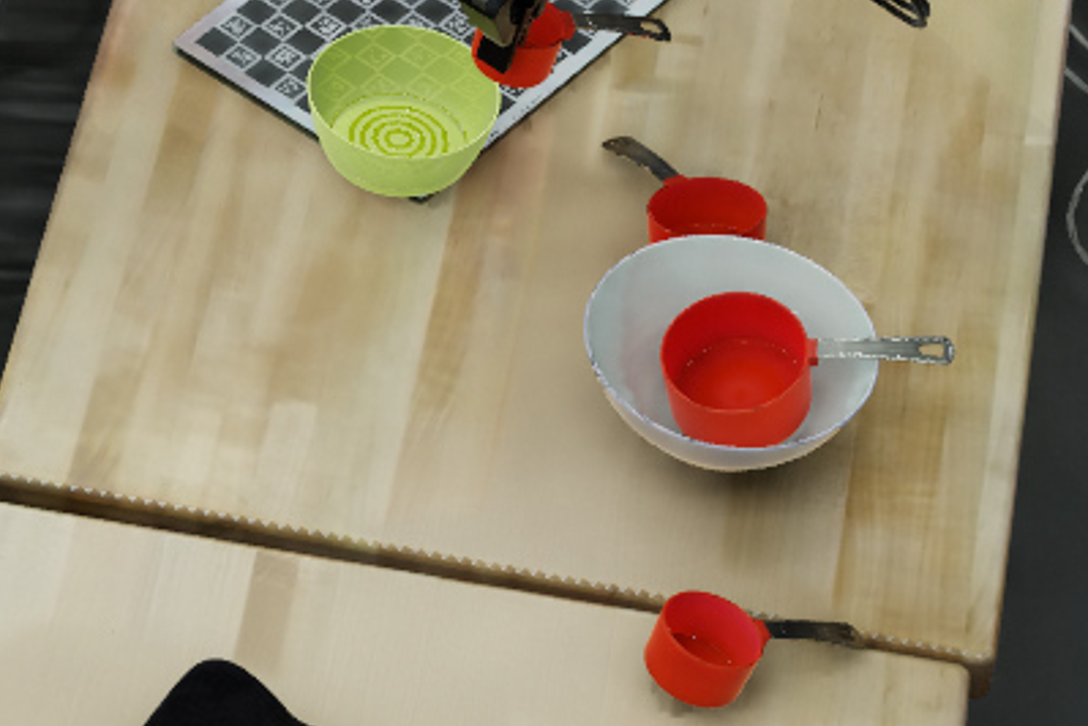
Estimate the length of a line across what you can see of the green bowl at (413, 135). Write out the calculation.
Physical size ≈ 11.5 cm
Opposite edges: (311, 110), (498, 110)
Apparent size = 498 - 311 = 187 px
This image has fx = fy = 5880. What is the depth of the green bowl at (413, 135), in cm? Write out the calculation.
Distance = focal length · physical size / apparent size = 5880 · 11.5 / 187 = 361.6 cm
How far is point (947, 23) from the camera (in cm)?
377.1
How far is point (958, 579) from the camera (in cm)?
342.4
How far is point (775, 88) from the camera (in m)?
3.71
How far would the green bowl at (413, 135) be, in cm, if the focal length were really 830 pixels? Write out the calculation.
Distance = focal length · physical size / apparent size = 830 · 11.5 / 187 = 51.0 cm
